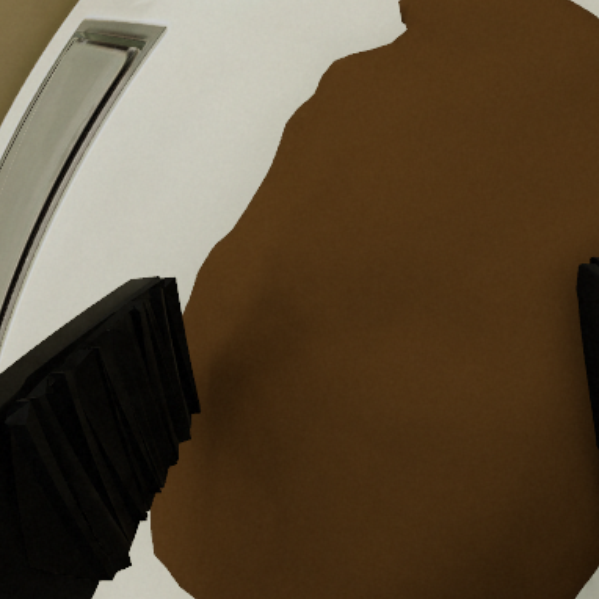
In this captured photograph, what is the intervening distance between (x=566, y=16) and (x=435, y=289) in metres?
0.078

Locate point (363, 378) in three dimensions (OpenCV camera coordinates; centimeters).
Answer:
(1.1, 1.4, 8.1)

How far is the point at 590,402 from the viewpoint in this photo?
0.065 m

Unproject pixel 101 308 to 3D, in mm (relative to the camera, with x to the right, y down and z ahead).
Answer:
(-31, 1, 68)

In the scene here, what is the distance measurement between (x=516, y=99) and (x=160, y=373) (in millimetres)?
90

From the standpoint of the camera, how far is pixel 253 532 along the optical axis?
0.277 ft

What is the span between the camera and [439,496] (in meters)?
0.068

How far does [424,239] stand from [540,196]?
0.083ft

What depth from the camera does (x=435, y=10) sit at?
0.097m

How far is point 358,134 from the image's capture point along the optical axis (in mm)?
103

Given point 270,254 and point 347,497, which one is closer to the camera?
point 347,497

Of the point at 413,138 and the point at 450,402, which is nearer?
the point at 450,402

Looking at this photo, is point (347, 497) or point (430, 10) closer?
point (347, 497)

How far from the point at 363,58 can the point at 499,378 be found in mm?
94

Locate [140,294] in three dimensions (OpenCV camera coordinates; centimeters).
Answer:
(-2.6, -0.1, 7.2)

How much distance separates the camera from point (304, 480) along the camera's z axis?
8.0 centimetres

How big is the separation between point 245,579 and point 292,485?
0.088ft

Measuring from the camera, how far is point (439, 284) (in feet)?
0.271

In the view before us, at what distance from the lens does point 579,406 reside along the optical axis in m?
0.066

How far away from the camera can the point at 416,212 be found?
0.089 meters

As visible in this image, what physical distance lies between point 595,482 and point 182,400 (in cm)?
7.4
